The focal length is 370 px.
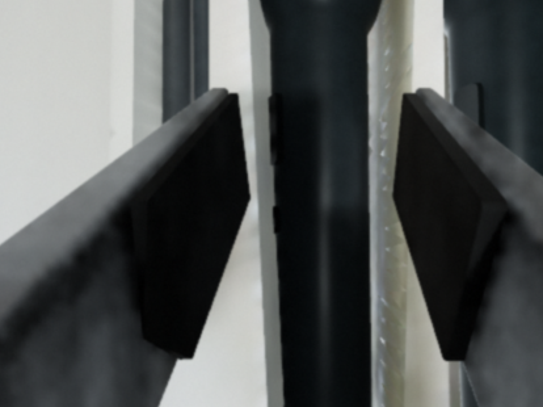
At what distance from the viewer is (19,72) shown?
174 mm

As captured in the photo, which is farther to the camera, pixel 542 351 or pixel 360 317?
pixel 360 317

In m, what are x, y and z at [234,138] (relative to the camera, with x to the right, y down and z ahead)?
(-0.007, -0.014, 0.084)

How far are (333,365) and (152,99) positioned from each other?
10.1 centimetres

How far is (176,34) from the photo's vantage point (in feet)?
0.42

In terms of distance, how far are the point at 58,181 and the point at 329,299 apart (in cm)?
12.4

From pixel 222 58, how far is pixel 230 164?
47 mm

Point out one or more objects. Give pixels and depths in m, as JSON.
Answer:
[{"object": "black microphone", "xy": [312, 80], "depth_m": 0.115}]

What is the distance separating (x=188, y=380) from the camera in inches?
4.28

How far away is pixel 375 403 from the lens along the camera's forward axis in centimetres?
13.0

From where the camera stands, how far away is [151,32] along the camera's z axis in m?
0.12

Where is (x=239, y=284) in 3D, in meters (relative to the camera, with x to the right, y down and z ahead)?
(-0.008, 0.023, 0.108)

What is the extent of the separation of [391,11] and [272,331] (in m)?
0.12

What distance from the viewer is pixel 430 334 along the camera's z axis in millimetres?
99

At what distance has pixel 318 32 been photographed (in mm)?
114

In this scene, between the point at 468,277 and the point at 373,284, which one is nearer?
the point at 468,277

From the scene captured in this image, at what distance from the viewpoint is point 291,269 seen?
118mm

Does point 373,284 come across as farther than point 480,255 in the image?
Yes
